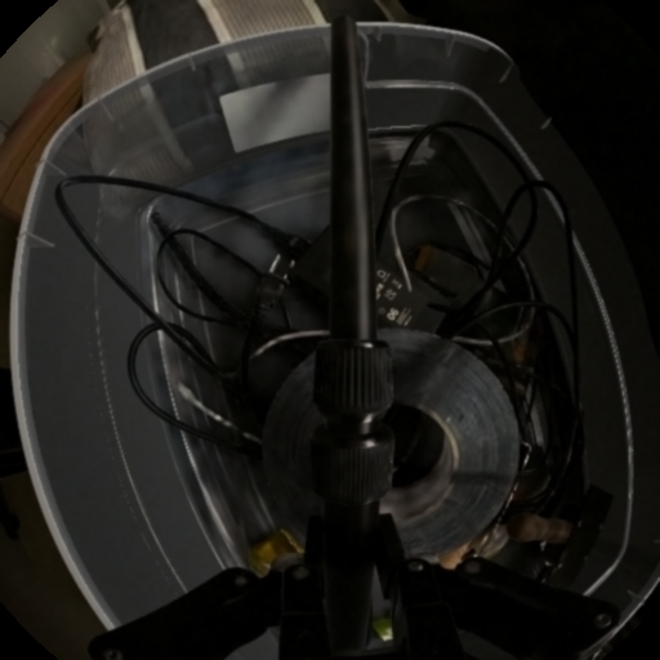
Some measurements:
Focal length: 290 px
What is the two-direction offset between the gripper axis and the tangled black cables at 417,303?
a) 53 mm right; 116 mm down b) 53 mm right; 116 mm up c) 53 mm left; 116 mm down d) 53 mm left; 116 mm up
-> b
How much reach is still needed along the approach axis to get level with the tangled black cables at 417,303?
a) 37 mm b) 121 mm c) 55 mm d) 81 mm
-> d
